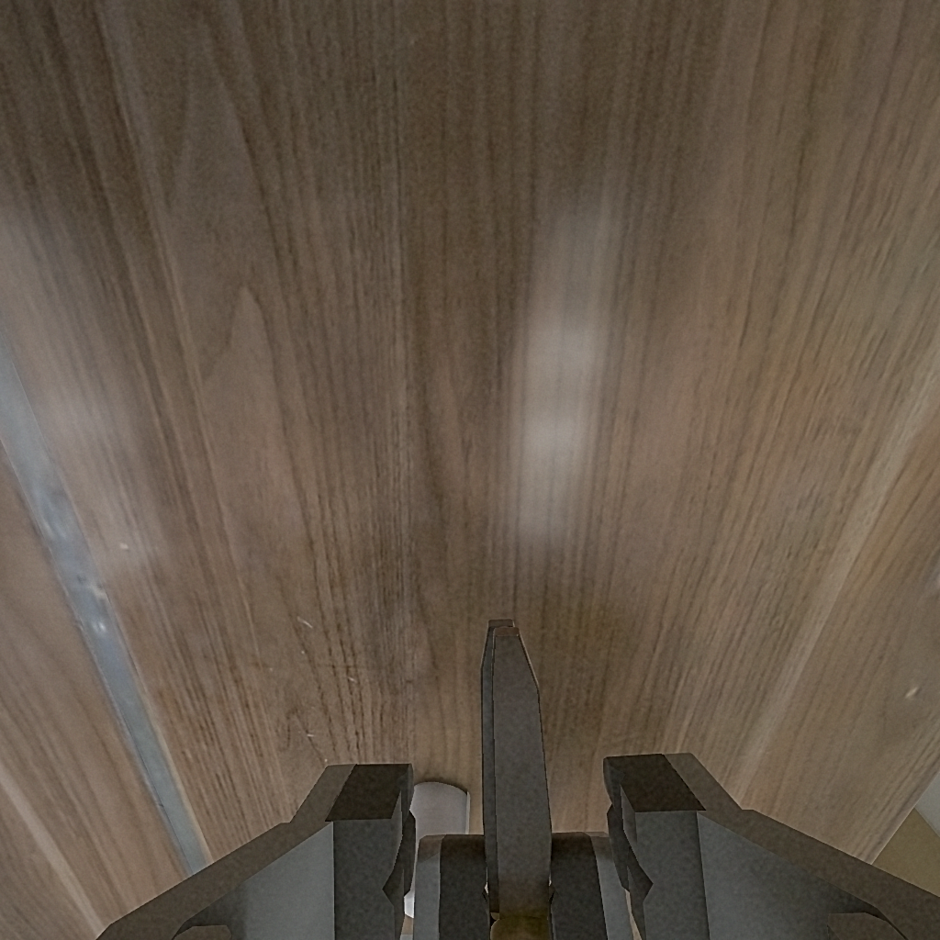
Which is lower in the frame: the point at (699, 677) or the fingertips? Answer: the fingertips
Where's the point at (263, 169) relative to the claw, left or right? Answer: left
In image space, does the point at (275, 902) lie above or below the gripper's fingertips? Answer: below
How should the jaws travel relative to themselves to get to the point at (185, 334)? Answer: 4.5 inches left, then 4.6 inches up, then 2.5 inches forward
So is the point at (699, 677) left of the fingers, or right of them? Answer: right
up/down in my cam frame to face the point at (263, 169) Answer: up
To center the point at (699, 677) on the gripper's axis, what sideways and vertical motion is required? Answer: 4.2 inches right, then 1.2 inches down
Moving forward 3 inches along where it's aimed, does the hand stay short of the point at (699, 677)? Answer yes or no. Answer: yes
